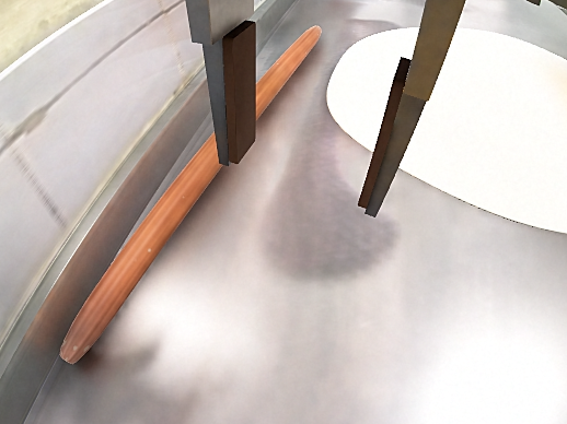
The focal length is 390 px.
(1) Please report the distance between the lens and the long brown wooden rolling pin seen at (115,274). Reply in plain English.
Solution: Somewhere near 23.4 centimeters.
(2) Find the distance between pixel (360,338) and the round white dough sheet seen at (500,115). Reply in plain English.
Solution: Around 29.4 centimeters.
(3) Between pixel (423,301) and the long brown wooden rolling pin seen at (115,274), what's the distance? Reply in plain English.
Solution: About 19.8 centimeters, straight-line.
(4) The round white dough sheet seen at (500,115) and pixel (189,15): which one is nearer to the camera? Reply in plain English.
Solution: Pixel (189,15), by the look of it.
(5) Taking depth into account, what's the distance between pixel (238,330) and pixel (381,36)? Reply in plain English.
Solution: Around 46.3 centimeters, point to point.
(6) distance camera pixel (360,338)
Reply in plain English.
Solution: It's 21.6 centimeters away.
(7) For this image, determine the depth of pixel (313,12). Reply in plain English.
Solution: Its depth is about 61.1 centimeters.
